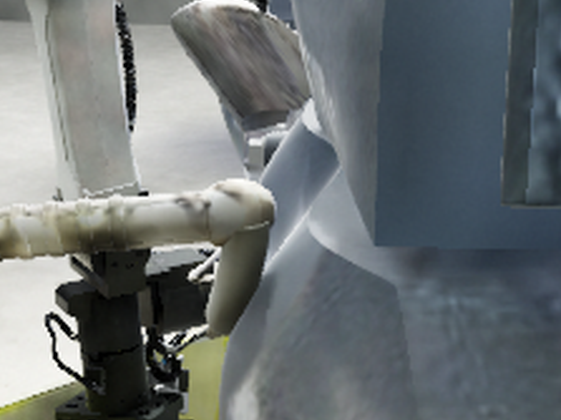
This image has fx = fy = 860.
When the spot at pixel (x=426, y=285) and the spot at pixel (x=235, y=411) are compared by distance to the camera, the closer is the spot at pixel (x=426, y=285).
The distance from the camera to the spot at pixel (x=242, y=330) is 8.2 in.
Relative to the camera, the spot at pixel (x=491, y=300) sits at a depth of 6.7 in.
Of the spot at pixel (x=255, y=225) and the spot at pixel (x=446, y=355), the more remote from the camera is the spot at pixel (x=255, y=225).
